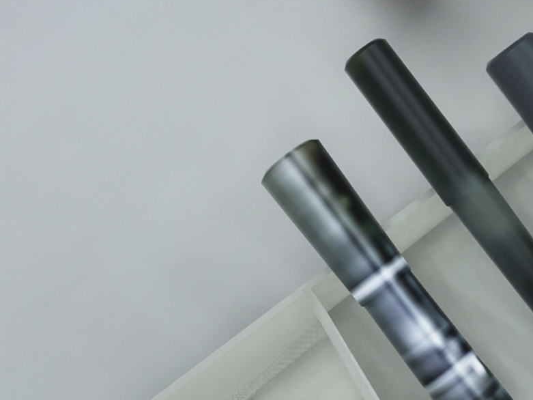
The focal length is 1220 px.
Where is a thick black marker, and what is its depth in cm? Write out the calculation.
Pixel: (355, 242)
Edges: (360, 305), (410, 268)
Size in pixels = √((410 − 360)² + (305 − 268)²) = 62 px
Actual size ≈ 1.6 cm
Distance = focal length × actual size ÷ size in pixels = 1220 × 1.6 ÷ 62 = 31.5 cm
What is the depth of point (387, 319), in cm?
31.0
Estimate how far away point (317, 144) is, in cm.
31.7
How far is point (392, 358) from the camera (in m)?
0.34
